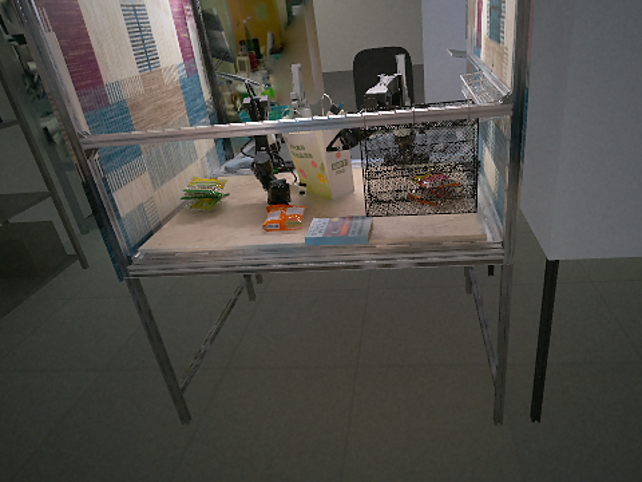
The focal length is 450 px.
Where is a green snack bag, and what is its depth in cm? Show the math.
Position in the image: (206, 188)
Edge pixels: (188, 184), (223, 187)
Size in the image = sqrt((223 - 188)^2 + (187 - 184)^2) = 35 px
Real size ≈ 12.4 cm
Depth = focal length * real size / size in the image = 450 * 12.4 / 35 = 159.4 cm
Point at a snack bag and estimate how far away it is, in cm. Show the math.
Position in the image: (288, 218)
Edge pixels: (267, 218), (302, 218)
Size in the image = 302 - 267 = 35 px
Real size ≈ 12.2 cm
Depth = focal length * real size / size in the image = 450 * 12.2 / 35 = 156.9 cm
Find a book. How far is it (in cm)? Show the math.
Position in the image: (352, 224)
Edge pixels: (309, 230), (373, 230)
Size in the image = 373 - 309 = 64 px
Real size ≈ 20.1 cm
Depth = focal length * real size / size in the image = 450 * 20.1 / 64 = 141.3 cm
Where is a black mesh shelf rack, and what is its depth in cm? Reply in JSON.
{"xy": [458, 165], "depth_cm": 124.0}
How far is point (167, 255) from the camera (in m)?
1.484
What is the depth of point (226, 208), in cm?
172.1
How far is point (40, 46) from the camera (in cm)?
114.9
